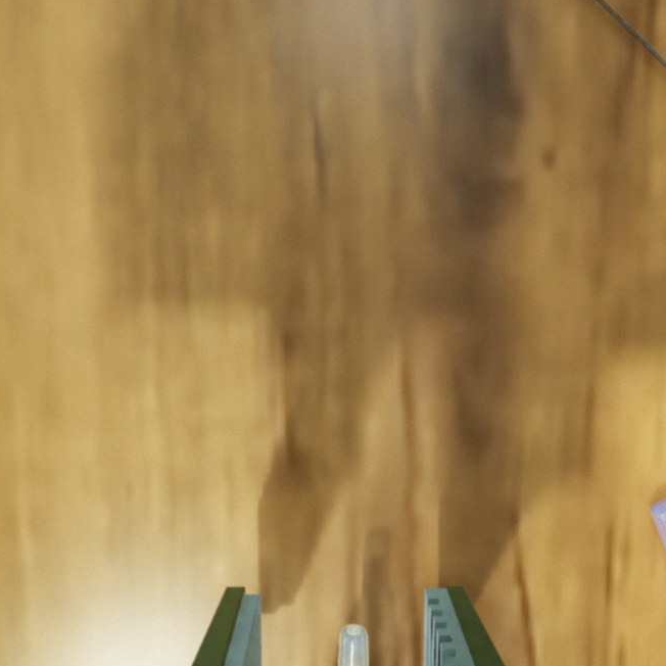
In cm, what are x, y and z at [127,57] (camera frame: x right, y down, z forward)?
(-3.9, -5.2, 12.5)

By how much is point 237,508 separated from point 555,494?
0.07m

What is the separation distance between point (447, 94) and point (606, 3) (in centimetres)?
3.3

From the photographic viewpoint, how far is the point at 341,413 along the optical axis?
0.434ft

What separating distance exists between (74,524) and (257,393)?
47 mm

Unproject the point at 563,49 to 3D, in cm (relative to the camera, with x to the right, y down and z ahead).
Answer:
(4.3, -5.3, 12.6)

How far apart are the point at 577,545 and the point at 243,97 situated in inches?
4.41

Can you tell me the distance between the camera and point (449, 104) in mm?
127

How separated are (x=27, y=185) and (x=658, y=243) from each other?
123 mm

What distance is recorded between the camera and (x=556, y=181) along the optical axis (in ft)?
0.42

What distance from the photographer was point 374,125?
127mm

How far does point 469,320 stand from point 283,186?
45 millimetres

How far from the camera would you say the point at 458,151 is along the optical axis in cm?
12.8

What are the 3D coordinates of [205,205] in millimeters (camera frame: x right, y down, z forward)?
(-25, -24, 128)

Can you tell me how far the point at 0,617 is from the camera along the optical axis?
5.35 inches

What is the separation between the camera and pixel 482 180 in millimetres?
128

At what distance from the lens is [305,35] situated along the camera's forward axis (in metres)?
0.12

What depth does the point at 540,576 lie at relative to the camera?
136 millimetres
